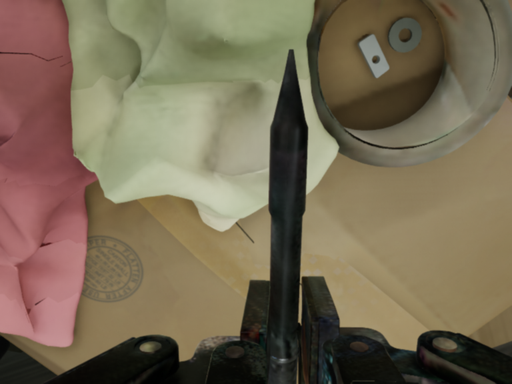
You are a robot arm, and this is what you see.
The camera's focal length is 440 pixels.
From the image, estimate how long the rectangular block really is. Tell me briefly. The estimated length of the rectangular block is 2.3 centimeters.
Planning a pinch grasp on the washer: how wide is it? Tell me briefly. For the washer, the width is 1.9 centimeters.
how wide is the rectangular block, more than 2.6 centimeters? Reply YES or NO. NO
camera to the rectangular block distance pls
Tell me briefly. The rectangular block sits 24.9 centimeters from the camera.
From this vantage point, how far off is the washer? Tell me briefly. The estimated depth of the washer from the camera is 25.0 centimeters.
